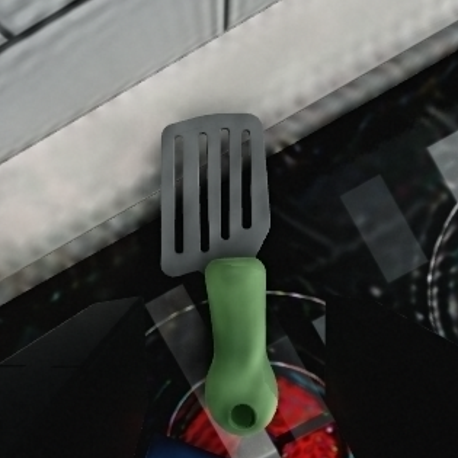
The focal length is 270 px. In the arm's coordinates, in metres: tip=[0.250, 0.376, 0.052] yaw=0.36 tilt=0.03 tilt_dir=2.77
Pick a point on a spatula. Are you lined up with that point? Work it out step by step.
Spatula: at (237, 340)
Spot straight below the gripper: (233, 334)
Gap right in the image ≈ 0.002 m
Gap up in the image ≈ -0.002 m
Image right, in the arm's axes = (cos(yaw), sin(yaw)) = (cos(0.36), sin(0.36)) = (0.936, 0.352)
Image up, in the arm's axes = (-sin(yaw), cos(yaw)) = (-0.352, 0.936)
Move = gap right · image right + gap up · image up = 0.002 · (0.936, 0.352) + (-0.002) · (-0.352, 0.936) = (0.003, -0.001) m
New position = tip + move = (0.250, 0.376) + (0.003, -0.001) = (0.253, 0.375) m
Distance to move = √(0.003² + (-0.001)²) = 0.003 m
Lined up (within 0.02 m)? 0.003 < 0.02, so yes
